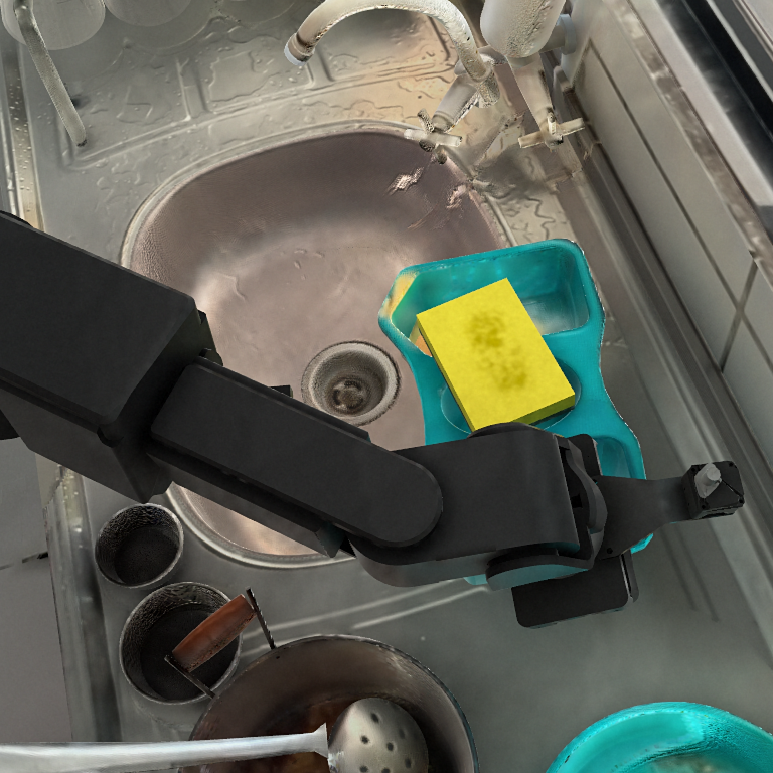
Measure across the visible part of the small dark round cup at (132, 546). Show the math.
Real size: about 6.6 cm
Edges: (94, 546), (182, 546)
Size in pixels = 182 - 94 = 88 px
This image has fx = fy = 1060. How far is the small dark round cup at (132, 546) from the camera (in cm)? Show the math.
Depth = focal length * real size / size in pixels = 1060 * 6.6 / 88 = 79.5 cm
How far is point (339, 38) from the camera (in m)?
1.054
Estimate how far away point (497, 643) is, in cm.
74.2
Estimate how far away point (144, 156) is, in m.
0.995
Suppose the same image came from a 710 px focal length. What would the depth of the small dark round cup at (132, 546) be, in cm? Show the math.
Depth = focal length * real size / size in pixels = 710 * 6.6 / 88 = 53.2 cm
